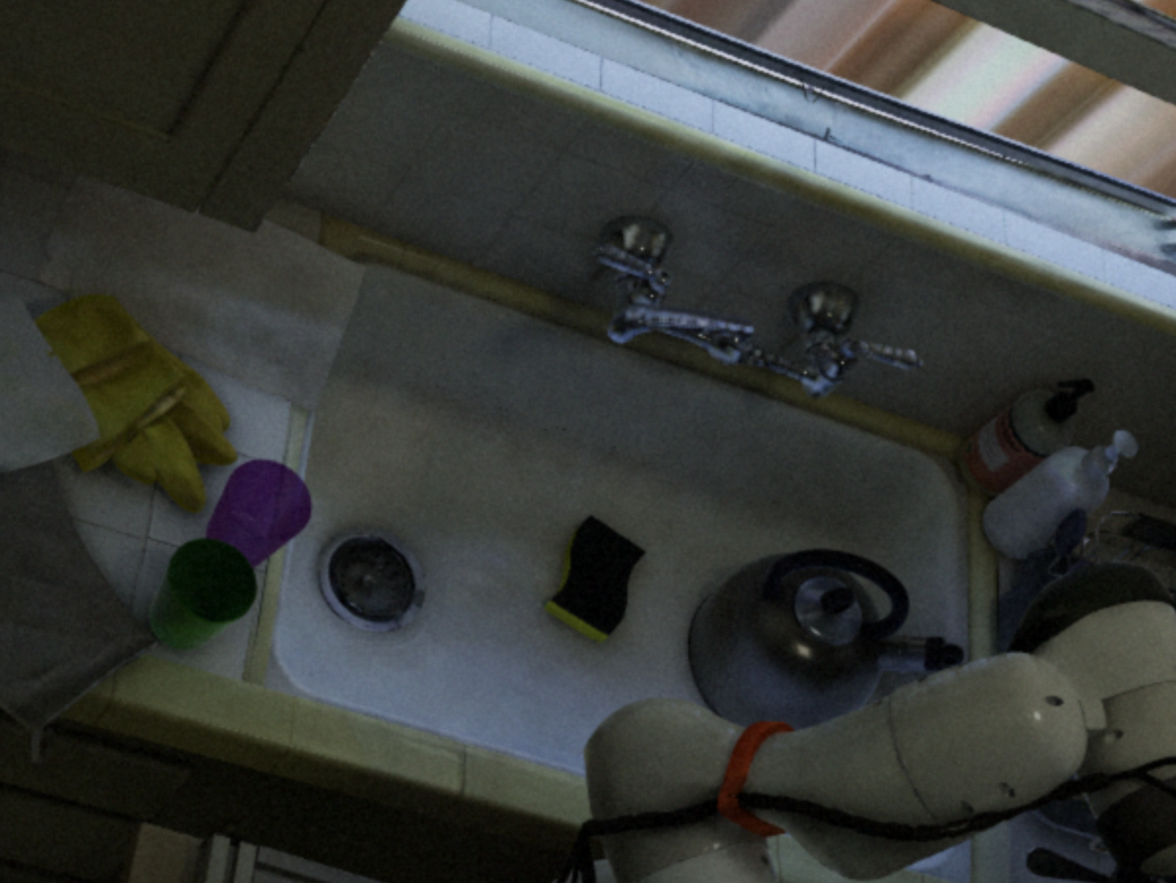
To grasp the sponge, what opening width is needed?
About 0.2ft.
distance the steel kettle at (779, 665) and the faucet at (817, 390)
About 0.9ft.
